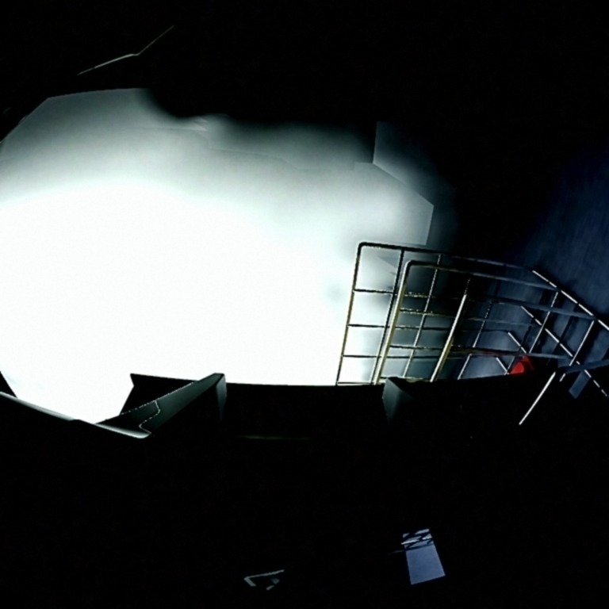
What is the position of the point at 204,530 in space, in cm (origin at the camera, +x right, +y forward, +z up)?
(-7.0, 14.9, -16.0)

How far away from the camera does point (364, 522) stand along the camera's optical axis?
0.142 meters

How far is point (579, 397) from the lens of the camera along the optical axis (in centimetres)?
8.9

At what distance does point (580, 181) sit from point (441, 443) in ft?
0.693

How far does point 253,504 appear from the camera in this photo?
119 millimetres

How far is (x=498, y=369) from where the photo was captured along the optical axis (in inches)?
8.81

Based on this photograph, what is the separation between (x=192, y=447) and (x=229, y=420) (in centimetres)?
3.7

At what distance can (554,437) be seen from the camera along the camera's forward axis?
0.107 ft

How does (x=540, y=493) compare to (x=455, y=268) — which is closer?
(x=540, y=493)

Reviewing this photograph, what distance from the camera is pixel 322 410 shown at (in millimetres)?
111

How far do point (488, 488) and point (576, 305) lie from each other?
17.5cm

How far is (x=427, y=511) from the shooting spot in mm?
64

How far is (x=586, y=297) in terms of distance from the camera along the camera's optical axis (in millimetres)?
127

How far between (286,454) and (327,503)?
0.055 m

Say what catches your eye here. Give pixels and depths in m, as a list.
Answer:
- wire basket [545, 390]: 0.076 m

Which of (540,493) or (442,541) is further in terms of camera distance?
(442,541)

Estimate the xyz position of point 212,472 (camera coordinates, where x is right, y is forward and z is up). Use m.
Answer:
(-0.038, 0.101, -0.070)

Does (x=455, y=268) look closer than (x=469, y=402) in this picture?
No
